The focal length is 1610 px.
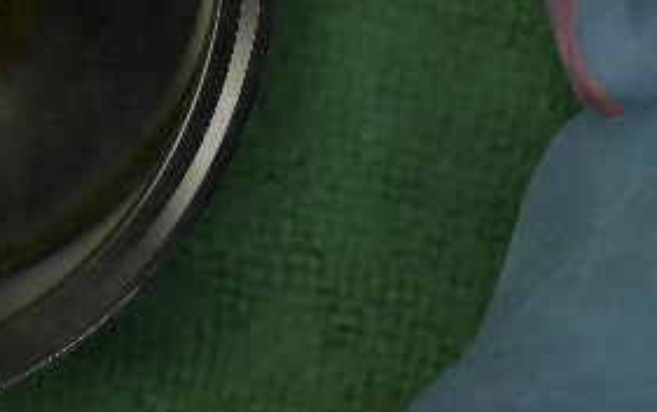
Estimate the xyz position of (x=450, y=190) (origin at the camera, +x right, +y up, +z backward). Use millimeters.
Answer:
(14, 2, -183)

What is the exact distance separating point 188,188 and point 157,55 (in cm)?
3.2

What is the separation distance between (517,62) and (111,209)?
0.158 feet

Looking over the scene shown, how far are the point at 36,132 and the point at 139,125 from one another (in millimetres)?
11

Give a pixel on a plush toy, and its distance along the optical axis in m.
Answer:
(637, 246), 0.140 m

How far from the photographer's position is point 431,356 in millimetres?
187

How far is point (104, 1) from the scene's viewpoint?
178mm

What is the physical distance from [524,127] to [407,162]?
14 mm

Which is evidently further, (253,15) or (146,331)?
(146,331)

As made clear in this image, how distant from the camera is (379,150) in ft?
0.599

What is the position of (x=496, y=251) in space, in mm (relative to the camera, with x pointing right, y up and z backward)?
(19, -5, -184)

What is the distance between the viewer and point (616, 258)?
0.140 m

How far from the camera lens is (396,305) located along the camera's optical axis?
0.186 metres

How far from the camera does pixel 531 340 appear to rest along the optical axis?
5.35 inches

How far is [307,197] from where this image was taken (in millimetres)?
184

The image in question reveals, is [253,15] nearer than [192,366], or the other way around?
[253,15]

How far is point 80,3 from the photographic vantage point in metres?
0.178
